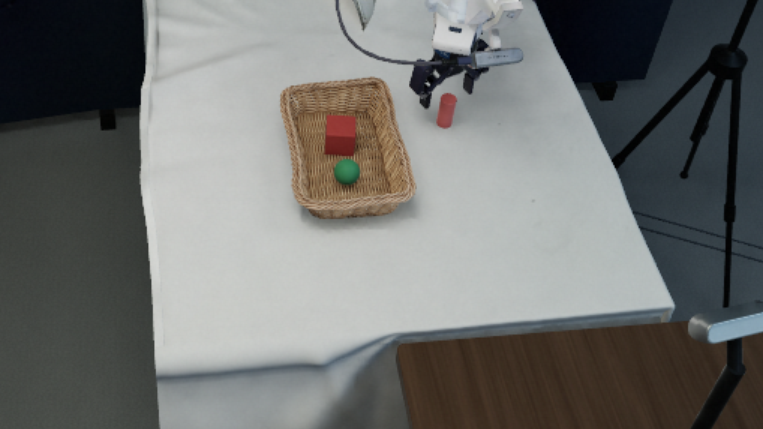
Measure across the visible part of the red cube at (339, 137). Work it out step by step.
Real size ≈ 6.9 cm
Edge pixels: (338, 155), (341, 115)
Apparent size = sqrt((341 - 338)^2 + (155 - 115)^2) = 40 px
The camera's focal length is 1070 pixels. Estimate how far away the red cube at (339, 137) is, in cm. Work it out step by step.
Distance = focal length * real size / apparent size = 1070 * 6.9 / 40 = 184.6 cm
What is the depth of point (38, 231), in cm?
262.3
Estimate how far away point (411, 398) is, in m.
1.55
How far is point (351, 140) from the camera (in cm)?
180.3
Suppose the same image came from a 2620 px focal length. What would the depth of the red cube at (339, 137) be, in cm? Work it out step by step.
Distance = focal length * real size / apparent size = 2620 * 6.9 / 40 = 451.9 cm
